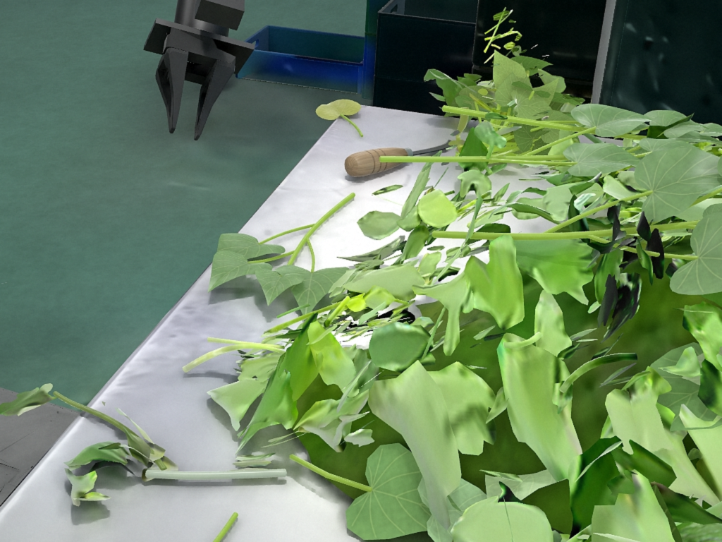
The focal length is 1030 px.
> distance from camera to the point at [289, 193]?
110.8 cm
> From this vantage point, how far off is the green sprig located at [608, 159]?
83.3 cm
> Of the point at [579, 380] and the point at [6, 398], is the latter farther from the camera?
yes
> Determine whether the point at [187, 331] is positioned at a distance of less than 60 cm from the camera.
no
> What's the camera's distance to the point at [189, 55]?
103.1 cm
